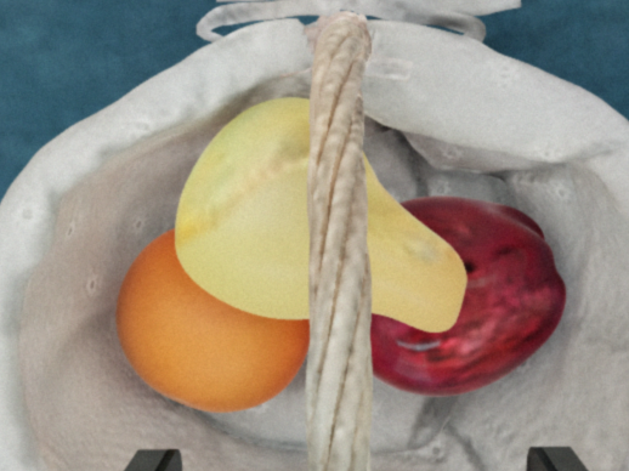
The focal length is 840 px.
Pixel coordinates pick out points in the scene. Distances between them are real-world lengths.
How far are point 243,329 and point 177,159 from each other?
0.07 metres

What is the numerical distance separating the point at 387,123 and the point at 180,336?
0.340ft

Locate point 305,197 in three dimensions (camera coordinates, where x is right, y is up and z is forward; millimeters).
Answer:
(-3, 11, 245)

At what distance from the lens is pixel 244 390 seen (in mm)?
309

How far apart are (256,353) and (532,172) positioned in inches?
4.96

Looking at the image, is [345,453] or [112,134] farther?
[112,134]

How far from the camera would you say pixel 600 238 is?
0.29 m

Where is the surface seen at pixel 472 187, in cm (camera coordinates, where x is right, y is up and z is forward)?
(6.8, 2.0, 35.5)

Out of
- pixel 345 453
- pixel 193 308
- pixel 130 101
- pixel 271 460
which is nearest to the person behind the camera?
pixel 345 453

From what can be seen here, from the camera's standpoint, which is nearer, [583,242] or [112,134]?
[112,134]

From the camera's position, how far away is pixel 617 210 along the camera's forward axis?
26.4 cm

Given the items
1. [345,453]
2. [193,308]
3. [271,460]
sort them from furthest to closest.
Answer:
[271,460] → [193,308] → [345,453]

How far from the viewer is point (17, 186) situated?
0.837 feet

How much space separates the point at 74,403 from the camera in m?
0.30

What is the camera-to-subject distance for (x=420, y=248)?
0.26 meters

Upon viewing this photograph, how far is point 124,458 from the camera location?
1.017ft

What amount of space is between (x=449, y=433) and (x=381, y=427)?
0.03 meters

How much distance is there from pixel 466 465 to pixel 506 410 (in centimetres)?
2.8

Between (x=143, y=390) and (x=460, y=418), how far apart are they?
130mm

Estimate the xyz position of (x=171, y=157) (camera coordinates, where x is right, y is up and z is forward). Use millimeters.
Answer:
(-54, 30, 322)

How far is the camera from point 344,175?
0.17m

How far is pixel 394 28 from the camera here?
253 mm
